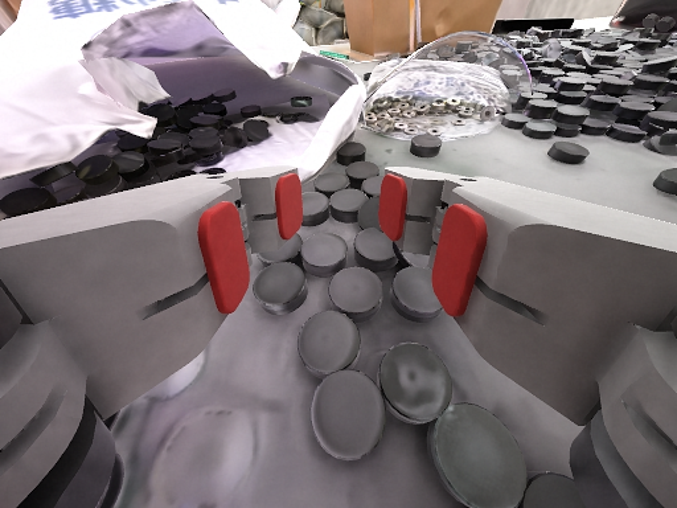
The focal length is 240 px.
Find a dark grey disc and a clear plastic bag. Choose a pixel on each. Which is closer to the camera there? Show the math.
Dark grey disc: at (323, 349), depth ≈ 12.6 cm
Clear plastic bag: at (463, 81), depth ≈ 36.9 cm
Depths: 12.6 < 36.9
Closer to the camera: dark grey disc
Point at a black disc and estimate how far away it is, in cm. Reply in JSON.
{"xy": [562, 148], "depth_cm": 25.5}
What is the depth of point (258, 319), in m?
0.153
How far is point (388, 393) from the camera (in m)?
0.111
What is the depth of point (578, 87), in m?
0.329
